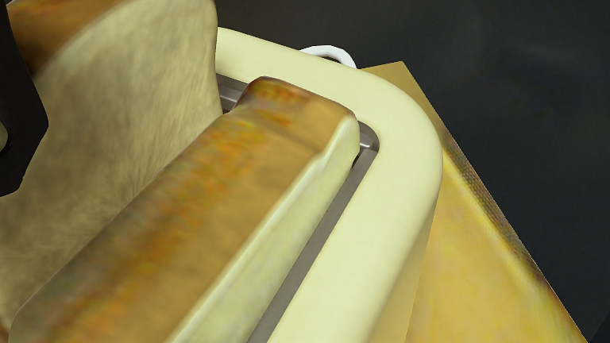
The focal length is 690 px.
In this image, the depth of the bread slice at pixel x=168, y=254 is roughly 14.4 cm.
In this image, the depth of pixel x=252, y=34 is roughly 46.9 cm.
In this image, the depth of pixel x=36, y=278 is roughly 16.2 cm.
In this image, the depth of pixel x=549, y=59 is roughly 58.9 cm.
